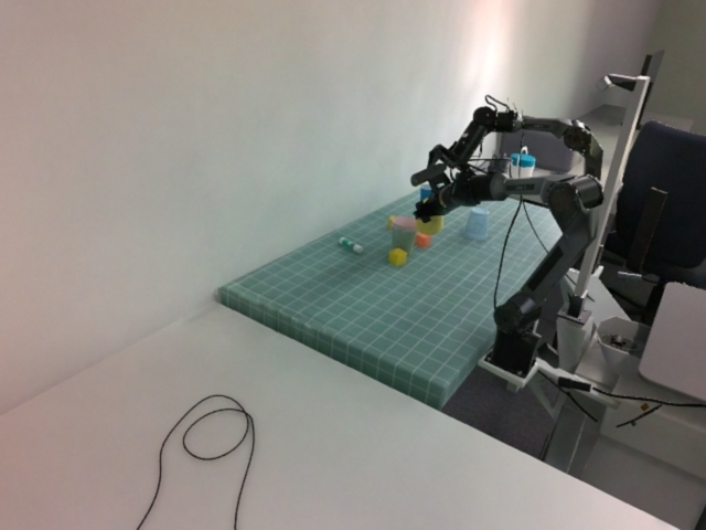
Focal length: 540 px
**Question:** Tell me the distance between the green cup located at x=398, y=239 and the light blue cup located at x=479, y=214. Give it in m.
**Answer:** 0.32

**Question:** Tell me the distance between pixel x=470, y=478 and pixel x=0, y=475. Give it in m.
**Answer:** 0.76

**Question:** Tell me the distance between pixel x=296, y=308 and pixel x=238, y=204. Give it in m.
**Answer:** 0.29

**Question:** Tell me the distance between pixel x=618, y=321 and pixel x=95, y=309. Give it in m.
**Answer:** 1.23

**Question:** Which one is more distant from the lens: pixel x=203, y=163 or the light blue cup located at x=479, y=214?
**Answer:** light blue cup located at x=479, y=214

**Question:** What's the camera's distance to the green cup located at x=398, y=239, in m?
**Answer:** 1.52

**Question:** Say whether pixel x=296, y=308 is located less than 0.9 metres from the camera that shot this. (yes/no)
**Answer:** No

